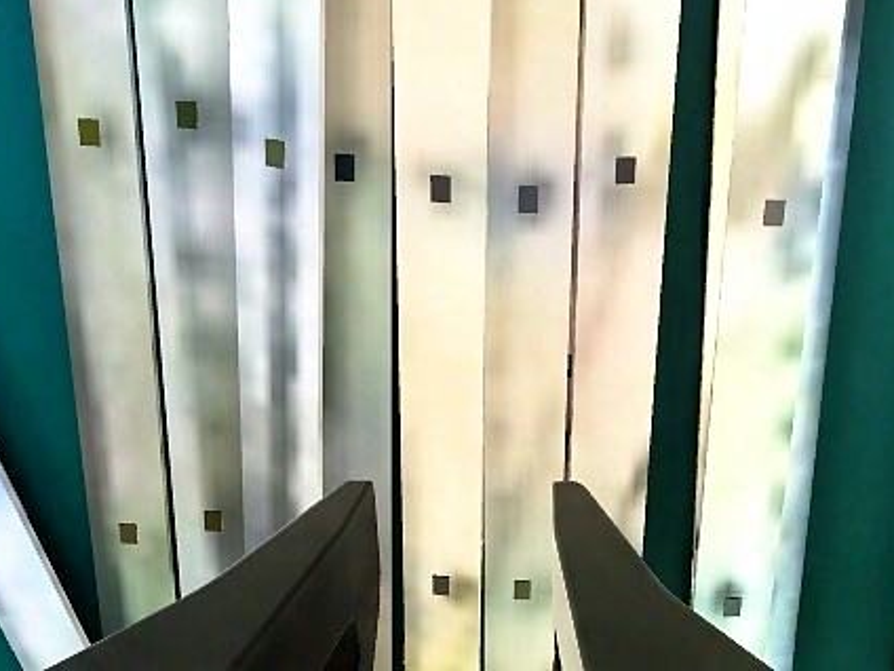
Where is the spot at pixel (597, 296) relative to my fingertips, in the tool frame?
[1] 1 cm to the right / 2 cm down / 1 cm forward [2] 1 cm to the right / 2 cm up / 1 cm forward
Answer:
[2]
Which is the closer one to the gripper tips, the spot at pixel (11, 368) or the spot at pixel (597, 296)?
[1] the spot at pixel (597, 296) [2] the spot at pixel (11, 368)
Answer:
[1]
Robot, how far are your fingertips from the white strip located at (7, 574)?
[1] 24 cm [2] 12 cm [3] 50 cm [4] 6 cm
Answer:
[4]
